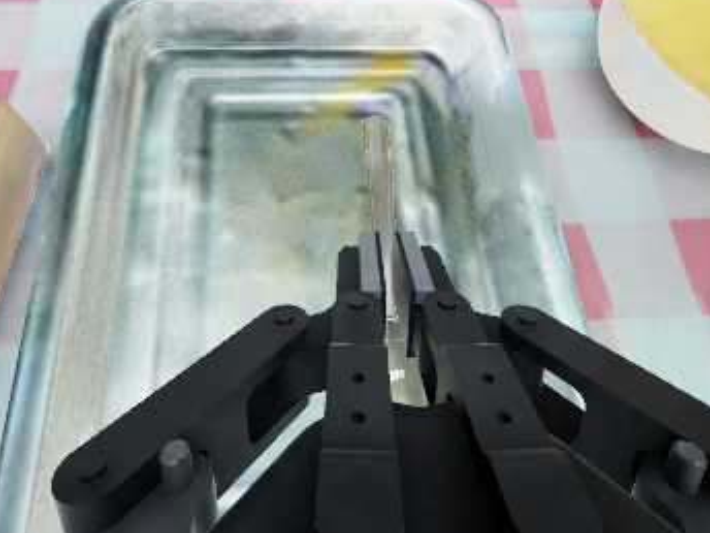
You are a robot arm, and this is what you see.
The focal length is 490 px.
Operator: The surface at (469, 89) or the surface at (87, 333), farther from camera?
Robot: the surface at (469, 89)
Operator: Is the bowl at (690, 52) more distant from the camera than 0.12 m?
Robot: yes
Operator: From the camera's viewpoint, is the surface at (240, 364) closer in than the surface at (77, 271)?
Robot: yes
